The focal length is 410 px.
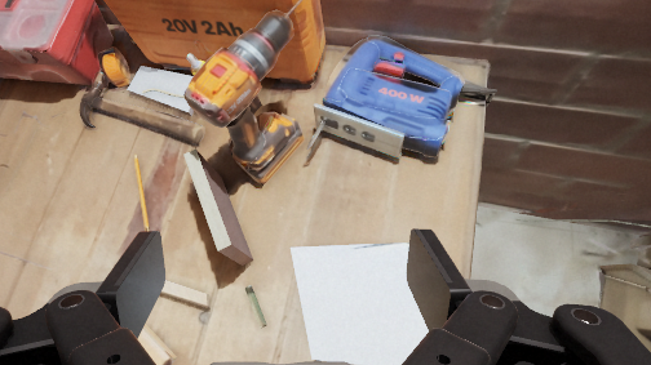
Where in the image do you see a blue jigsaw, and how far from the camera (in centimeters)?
[370, 116], 62.1 centimeters

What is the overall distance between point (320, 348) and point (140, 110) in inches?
19.60

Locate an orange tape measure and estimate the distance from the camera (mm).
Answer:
(113, 65), 706 mm

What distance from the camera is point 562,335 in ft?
0.315

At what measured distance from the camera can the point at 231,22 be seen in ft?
1.907

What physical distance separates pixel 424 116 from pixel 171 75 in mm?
456

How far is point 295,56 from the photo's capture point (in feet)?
2.061

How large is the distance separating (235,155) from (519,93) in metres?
0.524

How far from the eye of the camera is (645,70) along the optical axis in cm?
64.7

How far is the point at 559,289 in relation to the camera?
127.2 cm

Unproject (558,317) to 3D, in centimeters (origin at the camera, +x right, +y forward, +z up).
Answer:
(5.3, 9.8, -3.1)

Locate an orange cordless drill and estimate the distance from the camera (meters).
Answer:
(226, 83), 0.451 meters

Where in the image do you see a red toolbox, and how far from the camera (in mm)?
(0,34), 628 mm

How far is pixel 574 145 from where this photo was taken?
89.3 centimetres

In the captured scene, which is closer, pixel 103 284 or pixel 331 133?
pixel 103 284

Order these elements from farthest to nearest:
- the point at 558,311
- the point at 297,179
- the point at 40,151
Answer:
the point at 40,151 > the point at 297,179 > the point at 558,311

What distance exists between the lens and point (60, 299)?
95 millimetres

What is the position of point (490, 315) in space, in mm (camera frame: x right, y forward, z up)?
(38, 98, -31)

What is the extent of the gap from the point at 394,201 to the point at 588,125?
460mm

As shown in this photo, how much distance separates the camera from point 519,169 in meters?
1.058

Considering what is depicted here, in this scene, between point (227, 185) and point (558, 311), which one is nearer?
point (558, 311)
